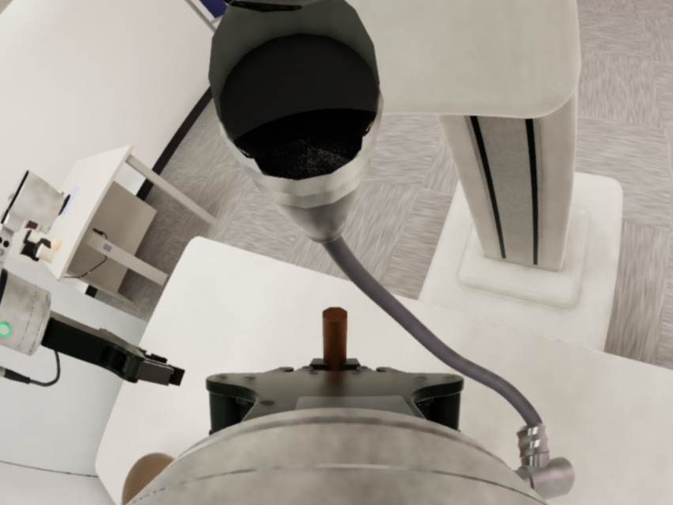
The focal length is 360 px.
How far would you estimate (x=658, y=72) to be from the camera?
1.089 metres

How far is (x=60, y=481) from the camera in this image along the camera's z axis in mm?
489

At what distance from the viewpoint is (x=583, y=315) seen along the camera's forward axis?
2.245ft

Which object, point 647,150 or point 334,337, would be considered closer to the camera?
point 334,337

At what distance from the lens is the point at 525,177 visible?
0.498m

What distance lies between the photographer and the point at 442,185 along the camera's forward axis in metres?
1.404

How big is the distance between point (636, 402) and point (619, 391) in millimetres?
25

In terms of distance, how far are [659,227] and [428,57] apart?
1.269m

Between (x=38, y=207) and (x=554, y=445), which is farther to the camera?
(x=554, y=445)

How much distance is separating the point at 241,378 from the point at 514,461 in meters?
0.338

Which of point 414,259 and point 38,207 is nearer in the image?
point 38,207

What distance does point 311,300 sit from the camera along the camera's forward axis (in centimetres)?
52.6

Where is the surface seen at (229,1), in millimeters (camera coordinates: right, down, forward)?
(-5, -11, 13)

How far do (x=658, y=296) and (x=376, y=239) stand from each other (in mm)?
1067

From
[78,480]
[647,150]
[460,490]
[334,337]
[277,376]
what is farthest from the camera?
[647,150]

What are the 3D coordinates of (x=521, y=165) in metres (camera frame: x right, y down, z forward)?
(0.273, -0.129, 0.479)

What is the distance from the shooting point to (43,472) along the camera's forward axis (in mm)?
477

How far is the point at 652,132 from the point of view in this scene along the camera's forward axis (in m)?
1.022

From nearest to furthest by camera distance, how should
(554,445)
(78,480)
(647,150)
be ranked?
(554,445) < (78,480) < (647,150)

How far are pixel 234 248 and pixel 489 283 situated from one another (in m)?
0.572

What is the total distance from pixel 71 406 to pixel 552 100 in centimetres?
89.6

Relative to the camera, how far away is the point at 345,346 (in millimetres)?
164

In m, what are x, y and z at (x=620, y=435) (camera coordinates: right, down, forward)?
(0.293, 0.187, 0.261)
